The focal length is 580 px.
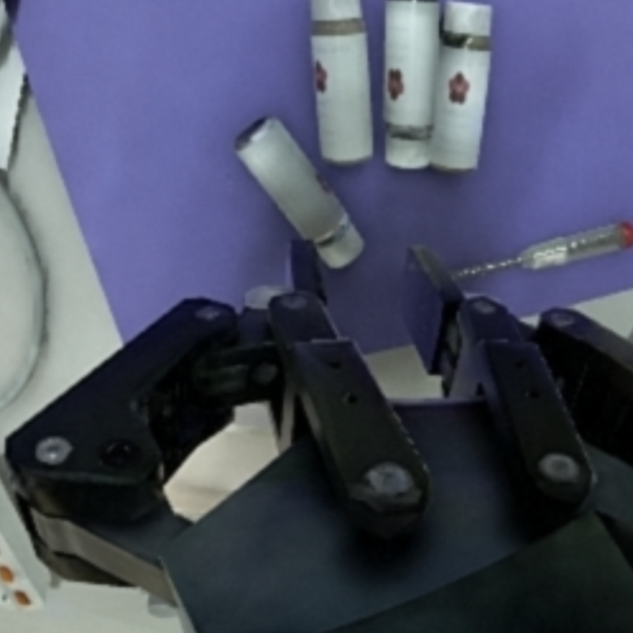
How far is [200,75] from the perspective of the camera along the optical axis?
239 millimetres

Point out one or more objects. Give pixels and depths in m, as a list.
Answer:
- small bottle [343,93]: 0.228 m

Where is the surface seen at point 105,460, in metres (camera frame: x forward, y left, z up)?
(0.075, 0.029, -0.021)

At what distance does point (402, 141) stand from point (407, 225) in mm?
57

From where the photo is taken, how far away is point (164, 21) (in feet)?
0.733

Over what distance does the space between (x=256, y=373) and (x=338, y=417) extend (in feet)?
0.139

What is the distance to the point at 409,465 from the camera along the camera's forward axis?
7.5 cm

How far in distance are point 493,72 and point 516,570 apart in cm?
26.1

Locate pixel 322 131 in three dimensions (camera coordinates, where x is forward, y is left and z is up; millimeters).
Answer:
(243, -4, 81)

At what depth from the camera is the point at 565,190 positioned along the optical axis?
0.291 meters

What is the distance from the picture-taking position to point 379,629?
0.043 metres

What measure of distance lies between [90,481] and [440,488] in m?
0.049

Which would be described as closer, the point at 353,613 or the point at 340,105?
the point at 353,613

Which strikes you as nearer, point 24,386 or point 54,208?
point 54,208

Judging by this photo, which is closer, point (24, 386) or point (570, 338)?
point (570, 338)

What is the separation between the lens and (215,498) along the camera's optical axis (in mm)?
376

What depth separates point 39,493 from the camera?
7.2cm

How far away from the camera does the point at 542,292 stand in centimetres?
32.6
